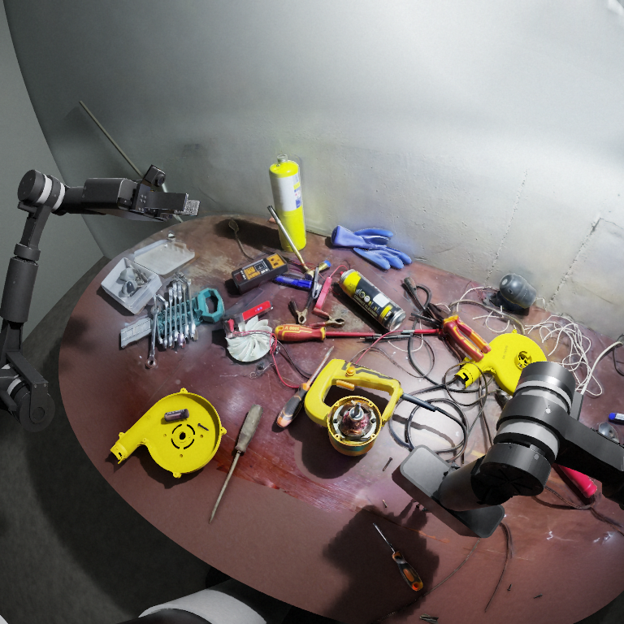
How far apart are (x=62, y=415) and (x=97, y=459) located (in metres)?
1.30

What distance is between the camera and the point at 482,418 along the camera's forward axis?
1.678ft

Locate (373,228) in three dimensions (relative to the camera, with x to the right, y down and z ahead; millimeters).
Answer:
(157, -213, 777)

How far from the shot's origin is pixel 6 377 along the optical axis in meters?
0.32

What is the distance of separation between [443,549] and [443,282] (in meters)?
0.59

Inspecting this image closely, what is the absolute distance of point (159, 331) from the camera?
677mm

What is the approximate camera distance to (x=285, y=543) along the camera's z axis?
411mm

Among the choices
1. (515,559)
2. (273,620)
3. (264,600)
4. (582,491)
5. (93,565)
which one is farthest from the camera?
(93,565)

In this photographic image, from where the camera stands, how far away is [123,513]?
40.18 inches

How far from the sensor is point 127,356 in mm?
662

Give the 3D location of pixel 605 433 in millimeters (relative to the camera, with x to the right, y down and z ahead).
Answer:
(611, 253, 417)

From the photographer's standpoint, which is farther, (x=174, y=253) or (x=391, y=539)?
(x=174, y=253)

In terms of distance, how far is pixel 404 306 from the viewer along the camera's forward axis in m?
0.69

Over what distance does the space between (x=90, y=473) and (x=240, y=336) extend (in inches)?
50.72

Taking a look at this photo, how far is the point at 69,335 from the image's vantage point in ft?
2.35

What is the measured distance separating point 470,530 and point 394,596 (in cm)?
21.2

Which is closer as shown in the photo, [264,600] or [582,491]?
[582,491]
